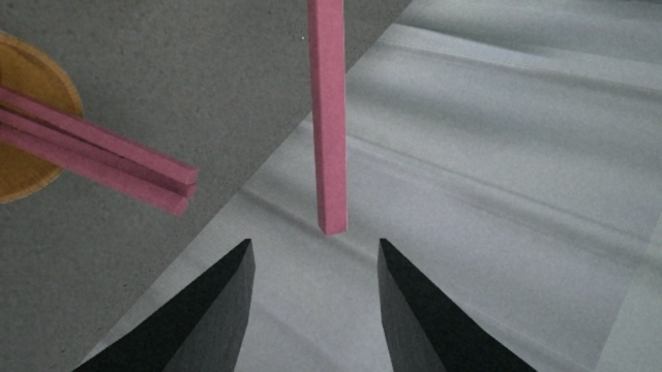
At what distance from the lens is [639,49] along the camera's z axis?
51.3 cm

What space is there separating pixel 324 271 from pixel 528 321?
0.648ft

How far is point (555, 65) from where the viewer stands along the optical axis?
497mm

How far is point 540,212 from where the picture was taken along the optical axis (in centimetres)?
40.3

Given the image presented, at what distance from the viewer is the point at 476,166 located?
46.4 centimetres

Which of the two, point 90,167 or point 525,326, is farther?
point 525,326

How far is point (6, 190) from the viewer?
0.708 ft

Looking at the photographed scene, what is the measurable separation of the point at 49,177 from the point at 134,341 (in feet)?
0.649

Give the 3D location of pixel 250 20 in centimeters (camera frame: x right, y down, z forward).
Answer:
(-8.1, -16.7, 43.3)

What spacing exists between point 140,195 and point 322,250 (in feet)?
0.955

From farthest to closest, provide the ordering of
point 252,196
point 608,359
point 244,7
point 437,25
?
point 437,25 → point 252,196 → point 244,7 → point 608,359

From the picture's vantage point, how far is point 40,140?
0.719ft

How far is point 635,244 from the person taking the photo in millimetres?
360

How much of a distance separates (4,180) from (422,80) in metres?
0.491

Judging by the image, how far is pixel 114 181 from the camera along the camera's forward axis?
206 mm

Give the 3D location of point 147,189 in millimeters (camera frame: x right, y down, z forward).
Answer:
(-87, 2, 204)

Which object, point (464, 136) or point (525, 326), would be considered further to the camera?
point (464, 136)
